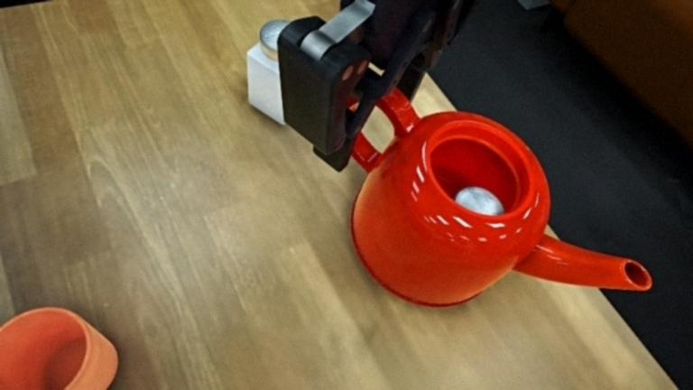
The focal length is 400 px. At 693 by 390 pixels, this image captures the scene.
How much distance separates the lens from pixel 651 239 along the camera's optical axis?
1.276 metres

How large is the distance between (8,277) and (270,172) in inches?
6.31

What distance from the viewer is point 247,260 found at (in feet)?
0.829

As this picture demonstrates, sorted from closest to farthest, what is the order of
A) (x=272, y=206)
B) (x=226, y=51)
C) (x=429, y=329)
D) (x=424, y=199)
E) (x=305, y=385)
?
(x=424, y=199) → (x=305, y=385) → (x=429, y=329) → (x=272, y=206) → (x=226, y=51)

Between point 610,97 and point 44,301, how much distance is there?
1883 mm

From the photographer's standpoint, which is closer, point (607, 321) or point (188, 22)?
point (607, 321)

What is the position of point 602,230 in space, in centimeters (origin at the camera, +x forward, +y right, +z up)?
(125.7, 80.4, -11.2)

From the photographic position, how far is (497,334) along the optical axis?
25.9 cm

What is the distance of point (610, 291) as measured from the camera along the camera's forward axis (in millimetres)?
1156

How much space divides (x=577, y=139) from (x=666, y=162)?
0.354 m

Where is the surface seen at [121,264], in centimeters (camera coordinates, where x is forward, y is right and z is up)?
(23.8, -13.4, -4.1)

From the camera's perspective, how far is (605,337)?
0.894ft

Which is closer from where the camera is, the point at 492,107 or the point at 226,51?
the point at 226,51

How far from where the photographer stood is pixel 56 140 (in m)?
0.268

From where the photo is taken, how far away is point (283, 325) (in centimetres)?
23.8

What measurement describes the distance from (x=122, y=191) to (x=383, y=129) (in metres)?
0.194

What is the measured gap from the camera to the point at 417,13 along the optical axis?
16.2cm
